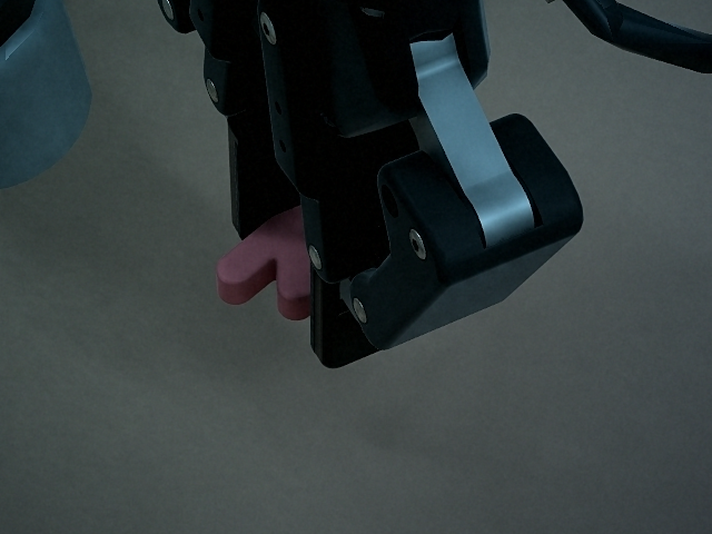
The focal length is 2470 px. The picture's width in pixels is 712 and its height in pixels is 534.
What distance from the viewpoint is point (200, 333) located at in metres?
0.554

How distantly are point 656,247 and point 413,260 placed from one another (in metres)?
0.174

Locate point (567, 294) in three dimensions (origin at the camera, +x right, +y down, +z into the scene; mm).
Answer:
(48, 6, 562)

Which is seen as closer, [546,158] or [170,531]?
[546,158]

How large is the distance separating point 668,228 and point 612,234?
0.013 metres

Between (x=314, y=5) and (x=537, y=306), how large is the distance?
0.165 m

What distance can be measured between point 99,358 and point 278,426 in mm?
44

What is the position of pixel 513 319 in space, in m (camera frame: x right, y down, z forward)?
(0.036, 0.012, 0.558)

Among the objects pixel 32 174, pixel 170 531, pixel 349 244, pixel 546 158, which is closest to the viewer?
pixel 32 174

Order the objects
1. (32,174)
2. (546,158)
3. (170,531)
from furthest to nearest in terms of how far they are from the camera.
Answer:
(170,531)
(546,158)
(32,174)

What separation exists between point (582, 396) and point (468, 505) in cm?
3.8

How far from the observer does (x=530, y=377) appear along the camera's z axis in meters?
0.549

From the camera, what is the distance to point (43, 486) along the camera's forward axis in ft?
1.744

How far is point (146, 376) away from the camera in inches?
21.56

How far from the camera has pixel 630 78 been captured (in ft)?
1.961

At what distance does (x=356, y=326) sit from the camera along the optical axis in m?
0.488

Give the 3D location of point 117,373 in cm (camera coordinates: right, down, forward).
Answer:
(-5.3, 2.4, 54.8)

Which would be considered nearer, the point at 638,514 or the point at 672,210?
the point at 638,514

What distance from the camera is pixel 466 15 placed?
398 mm

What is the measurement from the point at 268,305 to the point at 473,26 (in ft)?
0.560

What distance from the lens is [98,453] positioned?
1.760 feet

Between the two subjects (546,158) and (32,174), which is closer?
(32,174)

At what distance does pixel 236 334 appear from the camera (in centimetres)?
55.4
